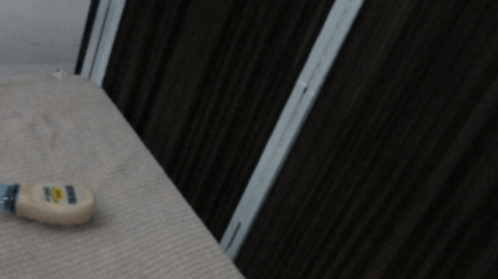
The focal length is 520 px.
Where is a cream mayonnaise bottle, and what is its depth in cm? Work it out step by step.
Pixel: (39, 200)
Endpoints: (43, 221), (48, 181)
Apparent size = sqrt((48 - 43)^2 + (221 - 181)^2) = 40 px
Actual size ≈ 6.5 cm
Depth = focal length * actual size / apparent size = 520 * 6.5 / 40 = 84.5 cm
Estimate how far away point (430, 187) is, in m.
0.926
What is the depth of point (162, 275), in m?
0.832
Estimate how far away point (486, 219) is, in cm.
85.8
